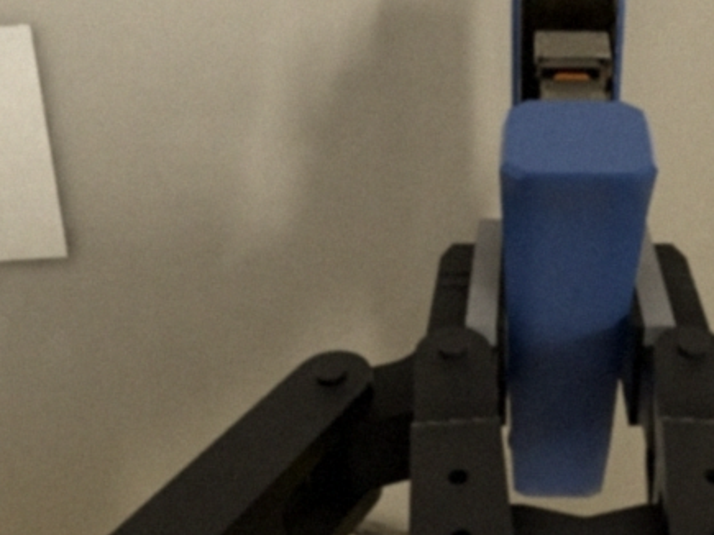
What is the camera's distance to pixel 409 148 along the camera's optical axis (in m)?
0.238

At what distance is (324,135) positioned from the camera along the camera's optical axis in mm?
240

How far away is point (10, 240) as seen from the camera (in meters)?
0.273

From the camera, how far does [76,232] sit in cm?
27.0

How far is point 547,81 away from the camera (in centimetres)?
13.4

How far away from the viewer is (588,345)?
0.151 meters

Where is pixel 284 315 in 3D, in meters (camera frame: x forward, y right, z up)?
(0.276, -0.020, -0.013)

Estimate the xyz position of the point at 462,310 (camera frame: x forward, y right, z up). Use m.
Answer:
(0.156, 0.019, -0.007)

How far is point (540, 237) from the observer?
12.8 centimetres

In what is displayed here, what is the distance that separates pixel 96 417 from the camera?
0.310 m

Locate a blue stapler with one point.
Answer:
(568, 86)

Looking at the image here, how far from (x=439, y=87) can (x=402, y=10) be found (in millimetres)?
23
